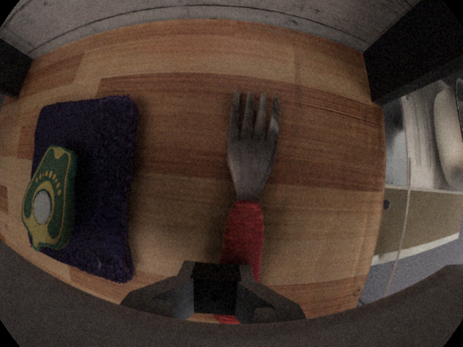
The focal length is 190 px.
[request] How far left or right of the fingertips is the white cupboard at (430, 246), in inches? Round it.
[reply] Right: 14 in
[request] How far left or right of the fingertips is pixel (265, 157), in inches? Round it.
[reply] Right: 1 in
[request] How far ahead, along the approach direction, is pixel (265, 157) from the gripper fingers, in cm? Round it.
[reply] 1 cm
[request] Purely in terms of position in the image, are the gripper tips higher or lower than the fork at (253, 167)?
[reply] Lower
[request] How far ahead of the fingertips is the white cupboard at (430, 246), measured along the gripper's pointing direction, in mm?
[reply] 91 mm
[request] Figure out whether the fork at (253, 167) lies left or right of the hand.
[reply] Right
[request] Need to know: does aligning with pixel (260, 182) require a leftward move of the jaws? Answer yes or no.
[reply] No
